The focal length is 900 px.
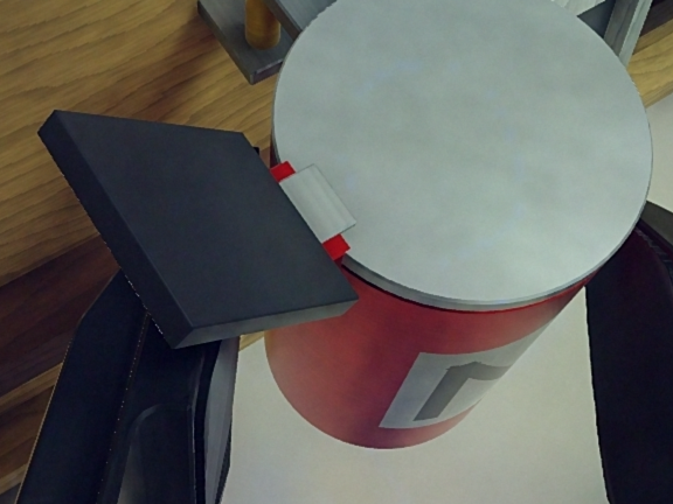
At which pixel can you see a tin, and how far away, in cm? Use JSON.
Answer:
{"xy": [389, 212], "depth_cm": 9.2}

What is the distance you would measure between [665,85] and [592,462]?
0.120 m

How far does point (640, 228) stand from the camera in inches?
4.09

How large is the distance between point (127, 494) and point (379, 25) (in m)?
0.058

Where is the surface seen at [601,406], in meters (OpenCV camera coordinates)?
(0.033, 0.019, 0.111)

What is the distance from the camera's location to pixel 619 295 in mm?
107

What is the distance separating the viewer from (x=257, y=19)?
0.401ft

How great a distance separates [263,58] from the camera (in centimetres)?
12.8

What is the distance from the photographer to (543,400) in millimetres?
247

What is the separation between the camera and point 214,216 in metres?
0.078

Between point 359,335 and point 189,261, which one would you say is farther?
point 359,335

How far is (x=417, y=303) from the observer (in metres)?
0.091

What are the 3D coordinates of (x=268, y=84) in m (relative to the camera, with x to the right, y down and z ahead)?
(-0.012, -0.030, 0.163)

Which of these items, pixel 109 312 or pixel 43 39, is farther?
pixel 43 39

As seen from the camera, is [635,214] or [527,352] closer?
[635,214]

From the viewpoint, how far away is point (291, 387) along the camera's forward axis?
0.145 metres

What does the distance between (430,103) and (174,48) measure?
2.17 inches

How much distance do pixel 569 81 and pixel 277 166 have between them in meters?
0.035
